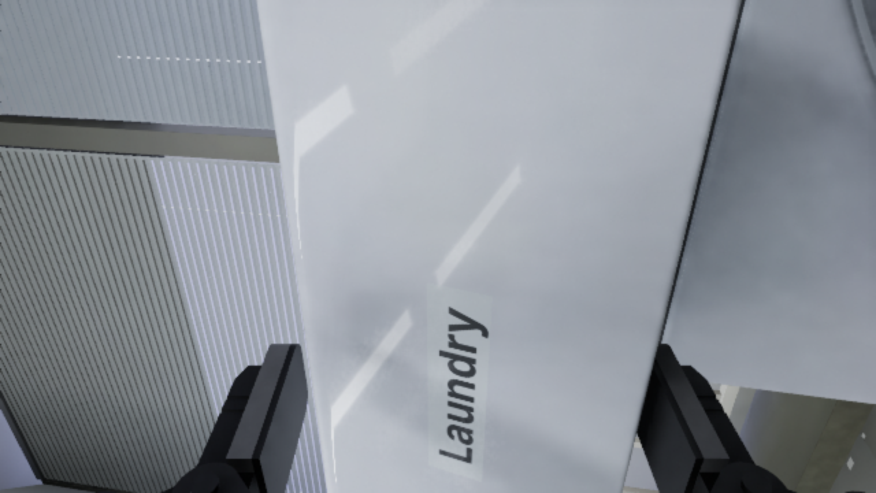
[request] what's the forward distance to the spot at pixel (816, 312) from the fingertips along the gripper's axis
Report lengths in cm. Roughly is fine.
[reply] Approx. 9 cm.
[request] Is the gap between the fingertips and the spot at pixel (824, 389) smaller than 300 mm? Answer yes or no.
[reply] Yes.
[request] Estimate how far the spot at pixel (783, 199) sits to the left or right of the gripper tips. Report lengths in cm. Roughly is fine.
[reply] 14 cm right.
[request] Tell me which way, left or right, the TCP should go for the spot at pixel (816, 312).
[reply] Right.
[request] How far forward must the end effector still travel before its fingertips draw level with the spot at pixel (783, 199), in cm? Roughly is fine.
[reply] Approx. 10 cm.
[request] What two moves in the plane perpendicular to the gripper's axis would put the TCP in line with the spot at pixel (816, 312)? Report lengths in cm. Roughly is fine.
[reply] 16 cm right / 5 cm down.
